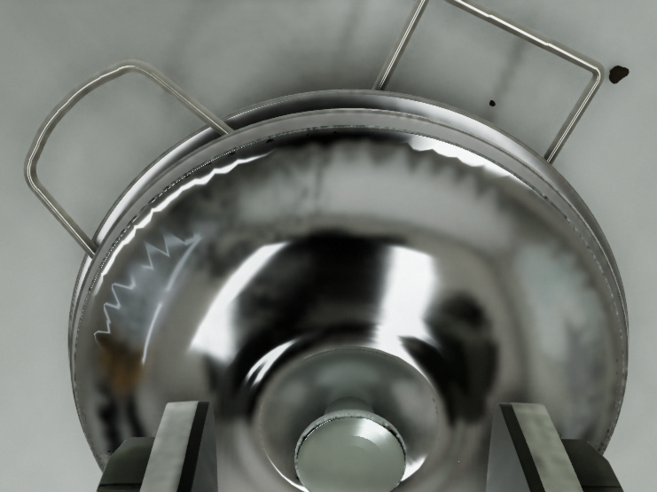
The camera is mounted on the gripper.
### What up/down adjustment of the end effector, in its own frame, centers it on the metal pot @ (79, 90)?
5.1 centimeters up

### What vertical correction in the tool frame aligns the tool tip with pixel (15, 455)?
4.5 centimeters down

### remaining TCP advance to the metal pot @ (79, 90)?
About 2.3 centimeters

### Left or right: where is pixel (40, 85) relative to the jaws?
Left

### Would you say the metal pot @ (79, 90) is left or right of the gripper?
Left

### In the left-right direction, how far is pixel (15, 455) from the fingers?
7.9 centimeters to the left

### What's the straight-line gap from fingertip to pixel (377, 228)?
About 3.5 centimeters

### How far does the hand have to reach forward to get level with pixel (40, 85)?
About 6.3 centimeters

